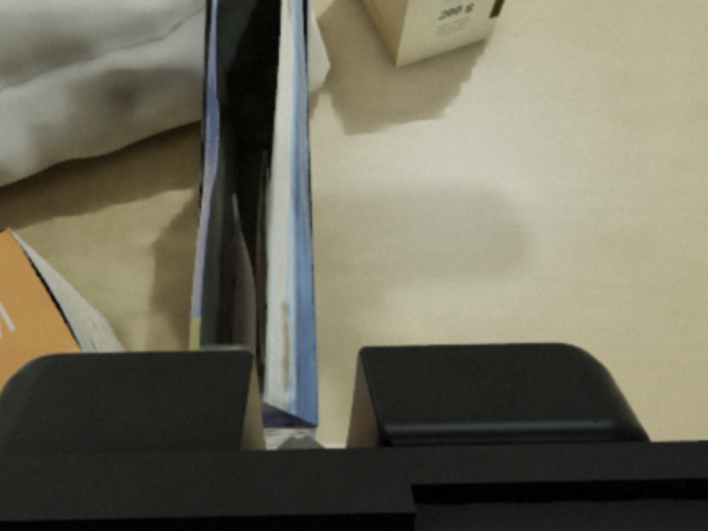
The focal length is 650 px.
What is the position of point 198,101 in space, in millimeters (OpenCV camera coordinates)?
(-89, -94, 363)

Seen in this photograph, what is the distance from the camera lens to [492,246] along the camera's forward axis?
396 millimetres

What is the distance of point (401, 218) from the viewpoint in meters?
0.398

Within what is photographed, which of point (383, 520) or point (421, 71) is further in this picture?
point (421, 71)

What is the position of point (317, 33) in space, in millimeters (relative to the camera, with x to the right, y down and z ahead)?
(-22, -134, 375)

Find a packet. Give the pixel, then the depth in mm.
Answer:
(238,263), 274 mm

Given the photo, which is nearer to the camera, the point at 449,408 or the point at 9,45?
the point at 449,408

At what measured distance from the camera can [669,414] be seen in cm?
36.8

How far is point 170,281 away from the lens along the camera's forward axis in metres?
0.375

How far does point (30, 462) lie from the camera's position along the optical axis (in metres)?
0.040

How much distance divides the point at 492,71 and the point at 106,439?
1.421 feet

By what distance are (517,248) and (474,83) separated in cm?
11.7

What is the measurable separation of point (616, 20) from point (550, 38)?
1.90 inches

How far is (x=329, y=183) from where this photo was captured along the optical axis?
40.3 centimetres

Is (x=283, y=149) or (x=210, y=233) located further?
(x=210, y=233)

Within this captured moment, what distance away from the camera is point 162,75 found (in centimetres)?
33.6

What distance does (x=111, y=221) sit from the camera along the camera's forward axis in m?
0.385

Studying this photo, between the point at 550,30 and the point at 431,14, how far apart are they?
0.103 meters
